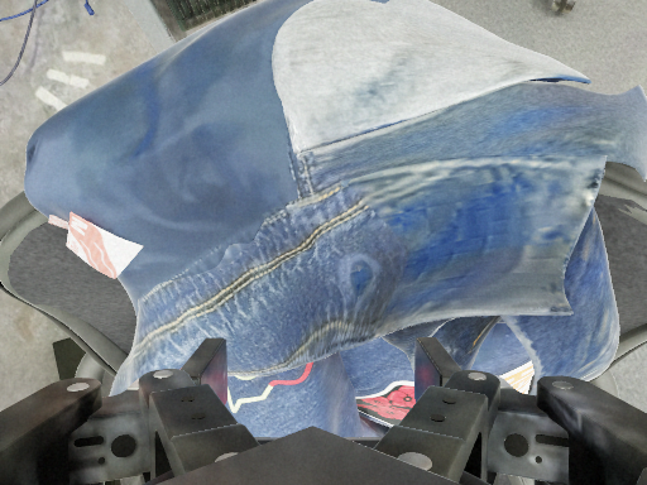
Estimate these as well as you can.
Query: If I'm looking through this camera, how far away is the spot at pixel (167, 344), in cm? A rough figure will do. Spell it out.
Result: Twenty-seven centimetres.
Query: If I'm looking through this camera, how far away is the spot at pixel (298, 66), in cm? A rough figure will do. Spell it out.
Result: Twenty-four centimetres.
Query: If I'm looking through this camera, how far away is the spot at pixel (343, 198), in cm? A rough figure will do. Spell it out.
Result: Twenty-three centimetres.
